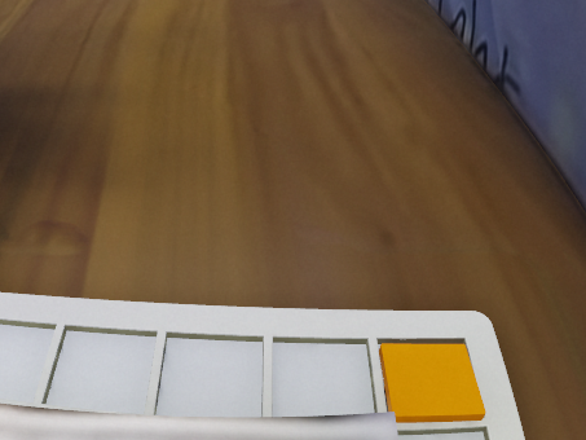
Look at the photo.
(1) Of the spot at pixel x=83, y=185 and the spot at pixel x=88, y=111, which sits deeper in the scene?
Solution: the spot at pixel x=88, y=111
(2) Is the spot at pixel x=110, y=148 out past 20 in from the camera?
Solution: no
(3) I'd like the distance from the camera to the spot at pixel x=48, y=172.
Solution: 8.5 in
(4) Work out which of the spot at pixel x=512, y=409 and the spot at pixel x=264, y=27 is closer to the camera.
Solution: the spot at pixel x=512, y=409
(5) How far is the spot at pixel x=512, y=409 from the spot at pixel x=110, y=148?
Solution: 7.2 in
